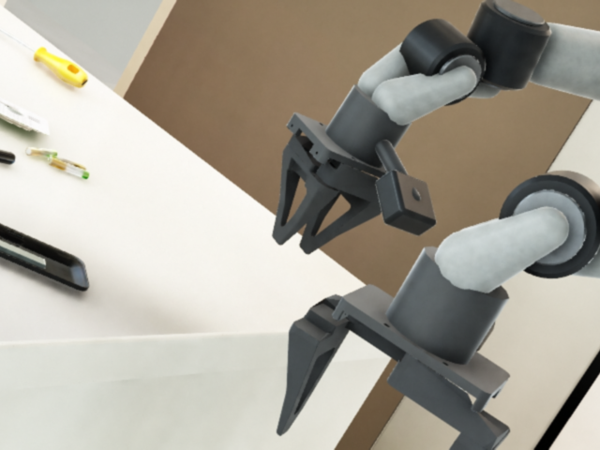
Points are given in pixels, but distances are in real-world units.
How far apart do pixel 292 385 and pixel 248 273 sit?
570 millimetres

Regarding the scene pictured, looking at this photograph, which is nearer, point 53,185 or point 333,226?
point 333,226

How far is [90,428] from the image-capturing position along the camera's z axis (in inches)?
48.21

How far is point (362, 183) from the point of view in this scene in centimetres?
127.3

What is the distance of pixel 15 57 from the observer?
68.44 inches

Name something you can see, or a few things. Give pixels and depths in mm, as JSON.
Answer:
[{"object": "yellow handled screwdriver", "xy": [63, 71], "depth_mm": 1743}]

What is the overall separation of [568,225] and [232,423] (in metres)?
0.65

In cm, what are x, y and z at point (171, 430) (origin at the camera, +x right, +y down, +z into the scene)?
(-11.2, 17.8, 134.0)

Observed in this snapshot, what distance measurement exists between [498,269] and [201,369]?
49.0cm

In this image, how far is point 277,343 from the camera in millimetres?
1387

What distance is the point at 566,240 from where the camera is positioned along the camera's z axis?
33.45 inches

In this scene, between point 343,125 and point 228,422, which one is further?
point 228,422

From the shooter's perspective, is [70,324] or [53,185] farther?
[53,185]

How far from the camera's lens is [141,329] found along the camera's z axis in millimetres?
1202

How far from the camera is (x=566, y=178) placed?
33.59 inches

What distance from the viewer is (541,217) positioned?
33.09 inches

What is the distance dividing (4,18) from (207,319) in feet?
2.35

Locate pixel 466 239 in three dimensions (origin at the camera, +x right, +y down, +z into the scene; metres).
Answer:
(0.093, 0.008, 0.868)
